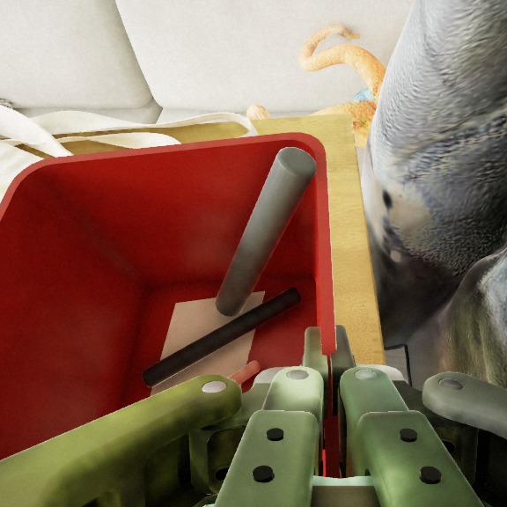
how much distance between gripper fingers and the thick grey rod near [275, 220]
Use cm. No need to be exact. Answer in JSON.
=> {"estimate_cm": 6}
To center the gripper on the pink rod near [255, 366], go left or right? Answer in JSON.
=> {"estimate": "left"}
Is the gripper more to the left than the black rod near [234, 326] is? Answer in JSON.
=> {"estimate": false}
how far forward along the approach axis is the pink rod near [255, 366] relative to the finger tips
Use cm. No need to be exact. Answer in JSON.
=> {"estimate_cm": 5}
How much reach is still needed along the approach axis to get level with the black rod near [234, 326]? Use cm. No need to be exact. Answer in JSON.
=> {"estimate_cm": 7}
